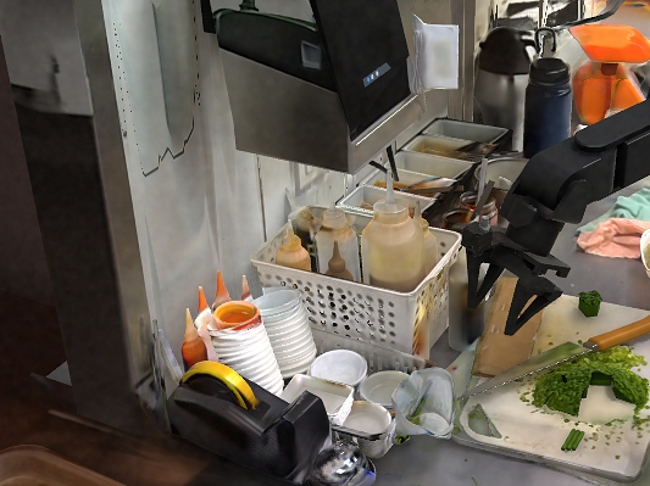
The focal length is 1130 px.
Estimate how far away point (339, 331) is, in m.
1.529
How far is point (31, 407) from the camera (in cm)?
148.7
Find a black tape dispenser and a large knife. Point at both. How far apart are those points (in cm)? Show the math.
Black tape dispenser: pixel (221, 412), depth ≈ 134.0 cm
Large knife: pixel (560, 350), depth ≈ 152.9 cm
Offset in the image plane ≈ 43.3 cm
Depth offset = 152.9 − 134.0 = 18.9 cm
Straight-line distance = √(offset in the image plane² + depth offset²) = √(43.3² + 18.9²) = 47.2 cm
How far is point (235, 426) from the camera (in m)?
1.337
